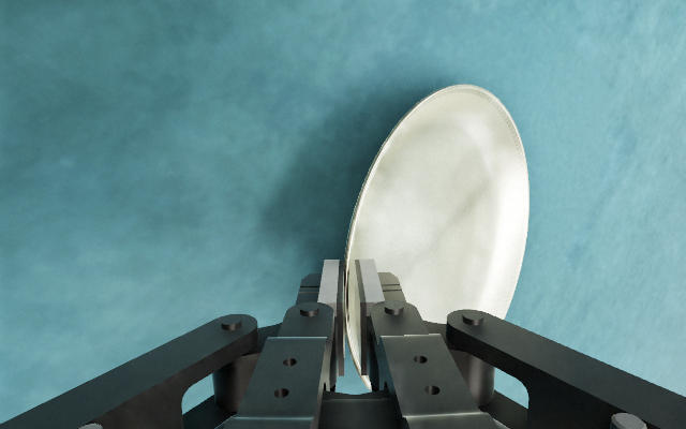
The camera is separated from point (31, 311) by 15.7 cm.
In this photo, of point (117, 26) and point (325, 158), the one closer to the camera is point (117, 26).
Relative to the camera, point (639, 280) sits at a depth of 31.3 cm.
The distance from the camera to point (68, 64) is 14.5 cm.
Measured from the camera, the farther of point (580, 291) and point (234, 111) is point (580, 291).
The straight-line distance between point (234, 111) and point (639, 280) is 29.4 cm.
